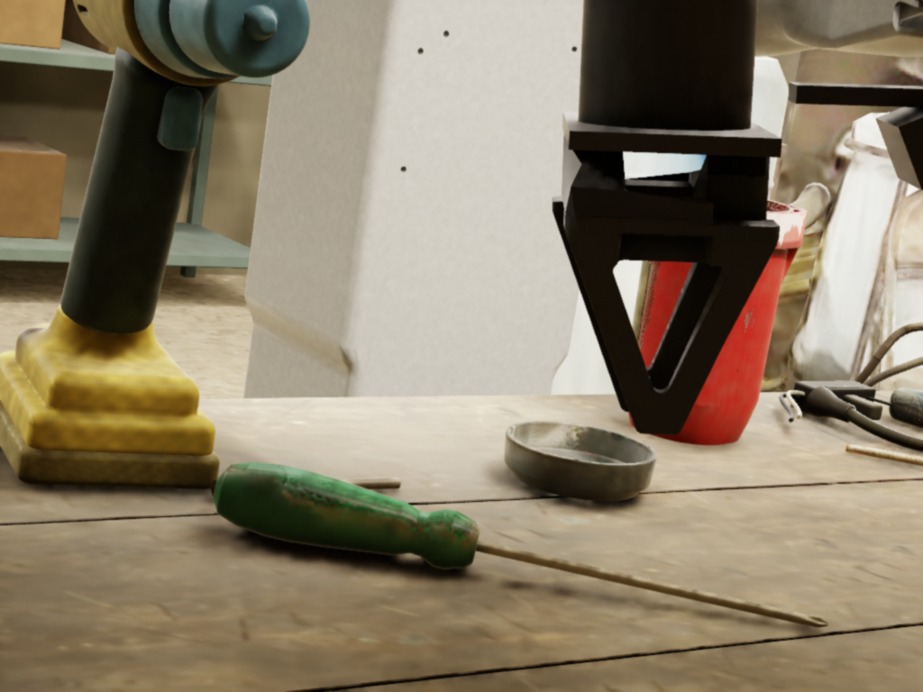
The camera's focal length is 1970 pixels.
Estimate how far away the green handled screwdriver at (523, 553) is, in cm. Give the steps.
Real size ≈ 21.2 cm
Edge pixels: (214, 487), (820, 617)
Size in pixels = √((820 - 214)² + (617 - 487)²) = 620 px
Depth = focal length × real size / size in pixels = 1970 × 21.2 / 620 = 67.4 cm
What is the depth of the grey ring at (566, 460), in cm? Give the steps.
Real size ≈ 6.1 cm
Edge pixels: (504, 449), (652, 473)
Size in pixels = √((652 - 504)² + (473 - 449)²) = 150 px
Depth = focal length × real size / size in pixels = 1970 × 6.1 / 150 = 80.1 cm
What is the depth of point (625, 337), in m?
0.638
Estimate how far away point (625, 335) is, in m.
0.638
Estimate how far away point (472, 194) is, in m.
1.297
